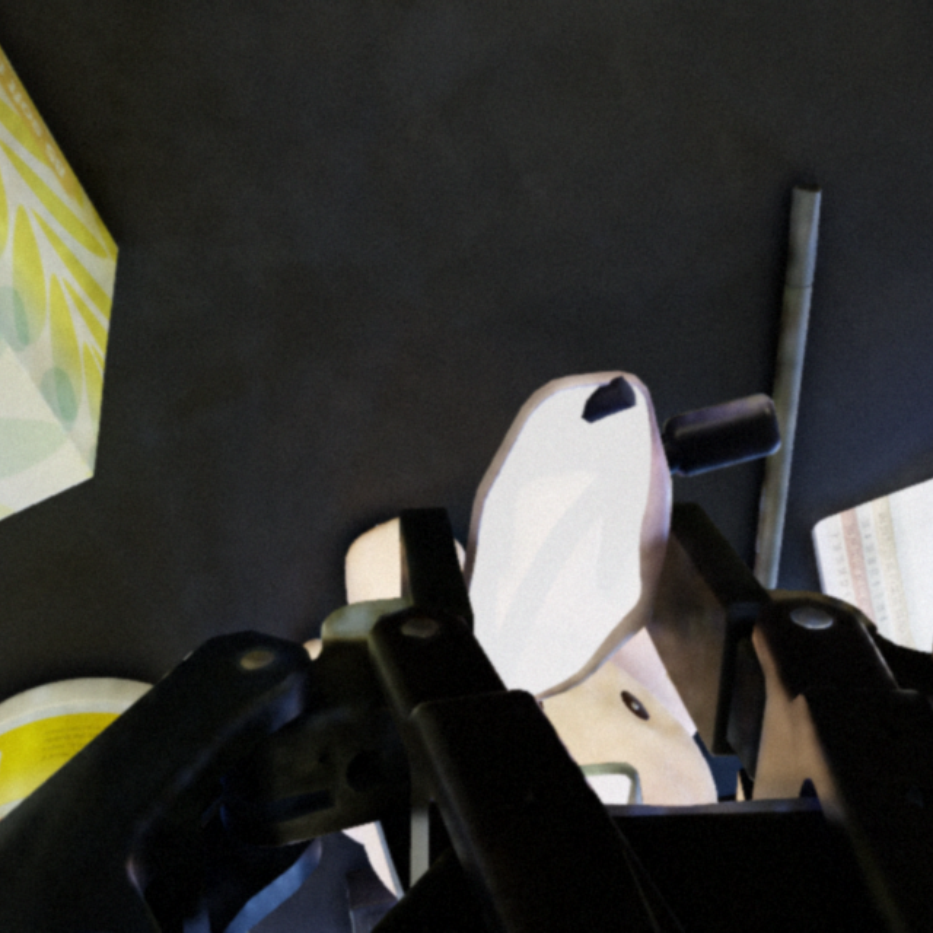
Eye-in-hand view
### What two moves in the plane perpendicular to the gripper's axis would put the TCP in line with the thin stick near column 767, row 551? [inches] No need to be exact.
It's 5 in right and 4 in down in the gripper's frame.

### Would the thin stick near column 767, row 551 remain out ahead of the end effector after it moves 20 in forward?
Nope.

